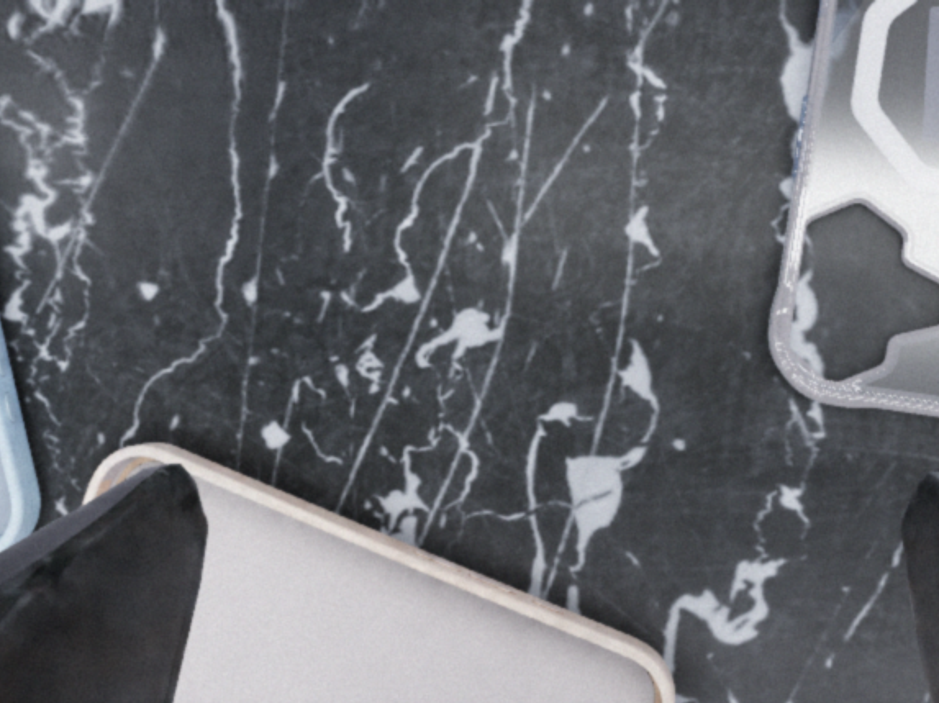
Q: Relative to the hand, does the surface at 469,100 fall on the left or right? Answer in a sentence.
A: I'm going with left.
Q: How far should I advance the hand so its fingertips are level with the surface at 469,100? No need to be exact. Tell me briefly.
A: Still 6 inches.
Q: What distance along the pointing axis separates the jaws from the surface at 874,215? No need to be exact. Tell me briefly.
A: 5 inches in the pointing direction.
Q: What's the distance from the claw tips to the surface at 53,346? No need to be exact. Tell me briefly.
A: Approximately 9 inches.
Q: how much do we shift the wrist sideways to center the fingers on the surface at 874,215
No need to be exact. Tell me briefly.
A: Probably 3 inches to the right.
